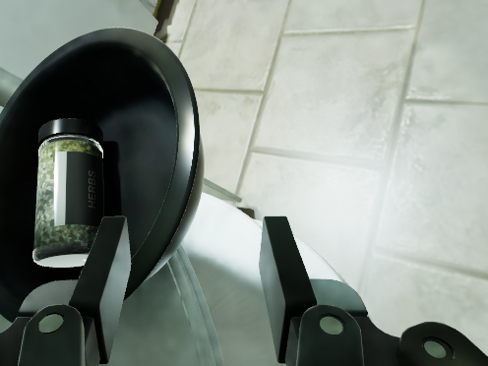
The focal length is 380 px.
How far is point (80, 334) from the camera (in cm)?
7.7
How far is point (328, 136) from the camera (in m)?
0.84
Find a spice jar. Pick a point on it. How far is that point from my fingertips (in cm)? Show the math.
Where the fingertips would meet: pixel (194, 236), depth ~ 12.5 cm
Spice jar: pixel (61, 195), depth ~ 23.3 cm
Ahead = object depth - fingertip depth = 23.3 - 12.5 = 10.8 cm
Right of the fingertips ~ -8.2 cm
Down from the fingertips ~ -0.6 cm
Total distance = sqrt(ahead**2 + right**2 + down**2) = sqrt(10.8**2 + (-8.2)**2 + (-0.6)**2) = 13.6 cm
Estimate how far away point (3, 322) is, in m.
0.29
